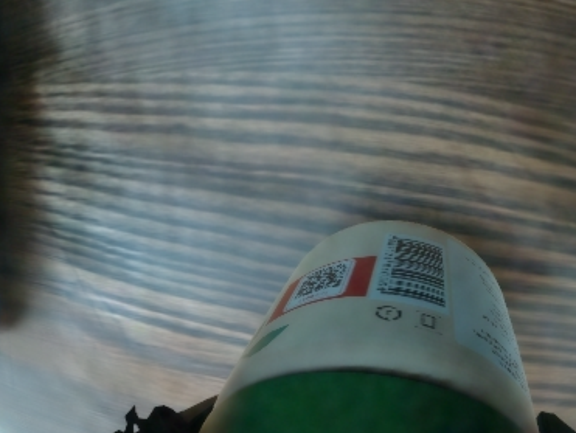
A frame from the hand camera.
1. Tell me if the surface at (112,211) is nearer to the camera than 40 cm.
yes
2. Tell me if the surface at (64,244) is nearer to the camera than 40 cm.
yes
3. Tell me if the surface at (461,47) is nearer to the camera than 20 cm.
yes
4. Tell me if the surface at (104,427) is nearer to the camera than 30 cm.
yes
